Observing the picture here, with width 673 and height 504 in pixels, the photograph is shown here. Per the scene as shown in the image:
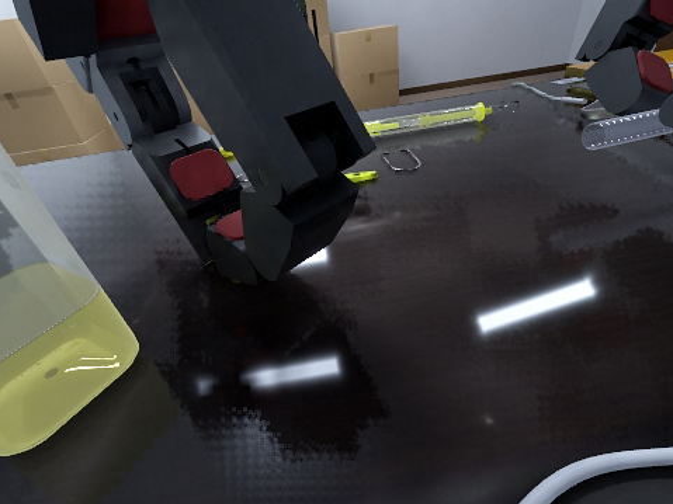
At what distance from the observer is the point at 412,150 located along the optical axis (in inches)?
15.11

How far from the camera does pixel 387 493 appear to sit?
0.396 ft

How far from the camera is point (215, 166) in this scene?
21.9cm

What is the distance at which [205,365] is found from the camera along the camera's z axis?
0.17 meters

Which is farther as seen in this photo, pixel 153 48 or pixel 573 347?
pixel 153 48

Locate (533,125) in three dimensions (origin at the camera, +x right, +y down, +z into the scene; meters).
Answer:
(0.231, -0.148, 0.405)

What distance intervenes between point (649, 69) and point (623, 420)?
0.26m

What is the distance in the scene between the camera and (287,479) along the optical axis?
0.419 ft

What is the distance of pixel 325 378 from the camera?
16.1 centimetres

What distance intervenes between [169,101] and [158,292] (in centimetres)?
12.6

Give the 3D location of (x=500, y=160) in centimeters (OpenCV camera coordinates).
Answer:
(16.0, -8.9, 33.6)

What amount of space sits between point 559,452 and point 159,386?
0.17m

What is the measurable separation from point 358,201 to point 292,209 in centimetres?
17.4

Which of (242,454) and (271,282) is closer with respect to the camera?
(242,454)

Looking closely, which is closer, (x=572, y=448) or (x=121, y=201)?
(x=572, y=448)

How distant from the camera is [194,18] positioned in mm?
107

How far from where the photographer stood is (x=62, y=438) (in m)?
0.15
